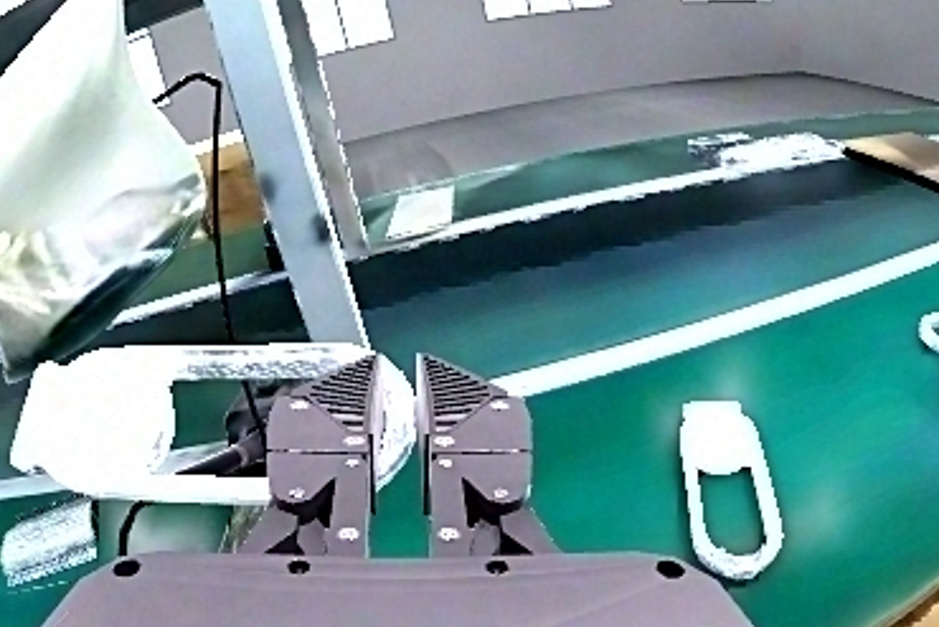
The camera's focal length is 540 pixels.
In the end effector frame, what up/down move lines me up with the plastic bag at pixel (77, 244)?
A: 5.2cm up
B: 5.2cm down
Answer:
A: 5.2cm up
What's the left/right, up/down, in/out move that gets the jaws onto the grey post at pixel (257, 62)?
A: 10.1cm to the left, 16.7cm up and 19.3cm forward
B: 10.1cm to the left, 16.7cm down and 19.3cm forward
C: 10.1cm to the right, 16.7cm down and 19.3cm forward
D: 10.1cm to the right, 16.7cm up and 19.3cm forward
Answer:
A: 10.1cm to the left, 16.7cm up and 19.3cm forward
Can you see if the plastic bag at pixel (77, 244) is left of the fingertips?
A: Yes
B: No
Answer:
A: Yes
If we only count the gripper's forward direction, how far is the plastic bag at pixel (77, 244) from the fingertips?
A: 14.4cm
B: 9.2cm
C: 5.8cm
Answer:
C: 5.8cm
